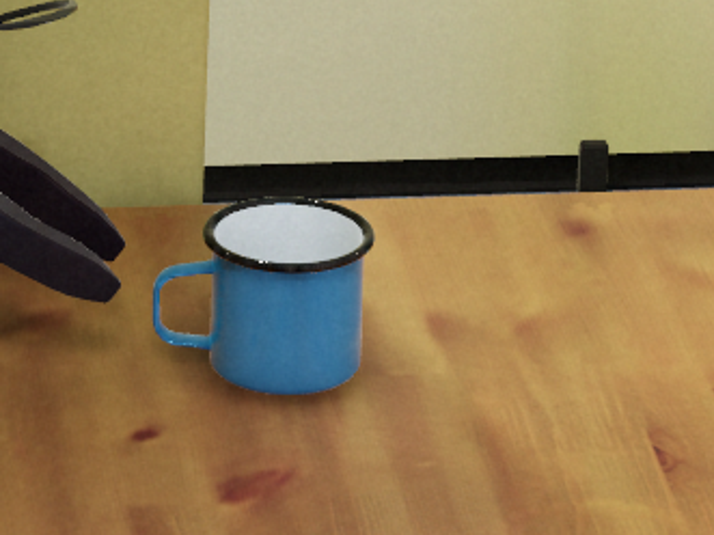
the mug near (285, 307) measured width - 0.11m.
